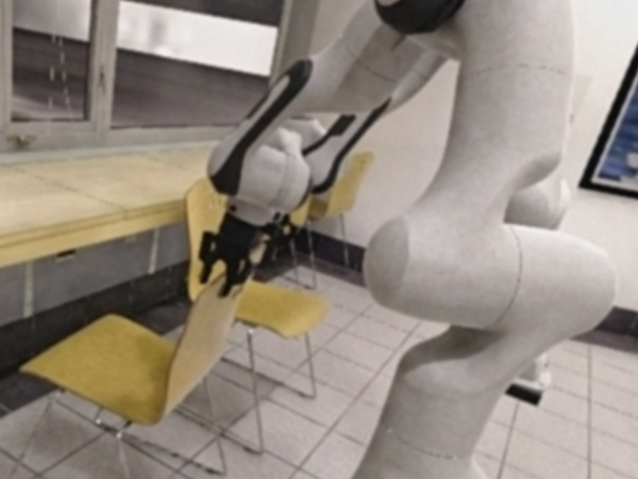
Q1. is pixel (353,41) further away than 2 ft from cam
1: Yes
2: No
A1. 1

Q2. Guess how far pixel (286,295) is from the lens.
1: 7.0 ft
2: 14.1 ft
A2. 1

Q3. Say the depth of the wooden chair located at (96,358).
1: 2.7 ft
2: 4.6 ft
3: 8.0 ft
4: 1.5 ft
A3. 2

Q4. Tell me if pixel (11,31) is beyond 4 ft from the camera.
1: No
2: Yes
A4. 2

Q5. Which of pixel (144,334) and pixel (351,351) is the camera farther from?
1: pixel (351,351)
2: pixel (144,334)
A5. 1

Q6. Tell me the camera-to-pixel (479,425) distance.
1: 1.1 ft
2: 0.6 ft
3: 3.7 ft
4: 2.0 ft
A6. 4

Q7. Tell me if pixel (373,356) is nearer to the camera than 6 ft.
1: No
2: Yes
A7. 1

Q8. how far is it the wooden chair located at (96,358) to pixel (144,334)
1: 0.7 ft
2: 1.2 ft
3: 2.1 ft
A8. 1

